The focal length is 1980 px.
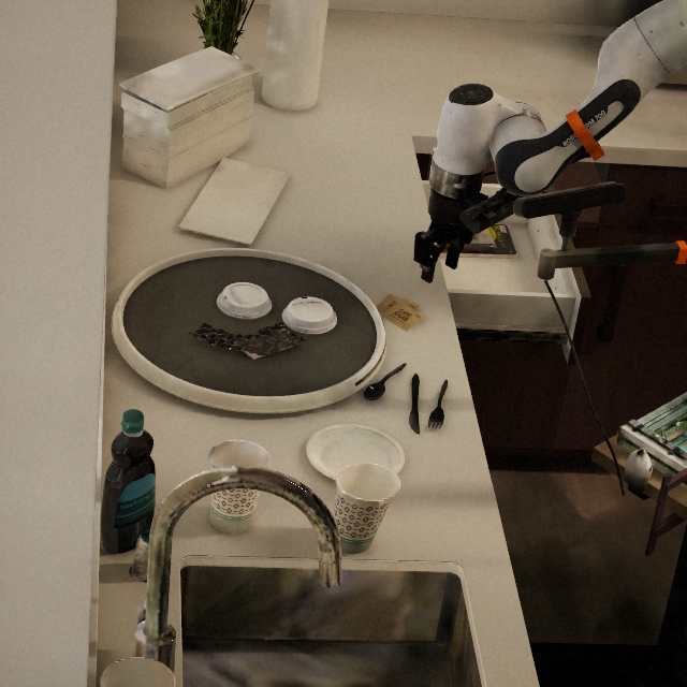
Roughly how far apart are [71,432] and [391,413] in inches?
56.16

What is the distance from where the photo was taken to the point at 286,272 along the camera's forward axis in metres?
3.434

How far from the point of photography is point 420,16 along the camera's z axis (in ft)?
14.463

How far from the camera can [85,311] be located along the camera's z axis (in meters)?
1.702

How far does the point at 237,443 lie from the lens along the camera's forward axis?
9.434 feet

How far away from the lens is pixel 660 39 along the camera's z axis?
3.104 metres

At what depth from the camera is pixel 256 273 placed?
342.1 centimetres

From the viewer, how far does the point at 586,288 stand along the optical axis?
11.896 feet

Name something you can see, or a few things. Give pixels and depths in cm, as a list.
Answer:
- flat off-white square [229,215]: 359.3 cm
- white cylinder [290,71]: 392.2 cm
- crumpled bag [257,342]: 322.6 cm

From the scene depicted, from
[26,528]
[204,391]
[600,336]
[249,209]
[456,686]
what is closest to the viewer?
[26,528]

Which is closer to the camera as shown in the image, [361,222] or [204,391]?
[204,391]

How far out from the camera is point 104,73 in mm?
1575

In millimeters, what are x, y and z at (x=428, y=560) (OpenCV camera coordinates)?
(124, 315, 2875)

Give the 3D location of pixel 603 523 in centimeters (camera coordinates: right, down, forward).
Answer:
(57.6, 39.8, 439.0)

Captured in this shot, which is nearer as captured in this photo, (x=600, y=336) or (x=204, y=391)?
(x=204, y=391)

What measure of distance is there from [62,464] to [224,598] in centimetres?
112.8

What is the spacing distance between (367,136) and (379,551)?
1.258 meters

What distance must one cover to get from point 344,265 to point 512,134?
48.9cm
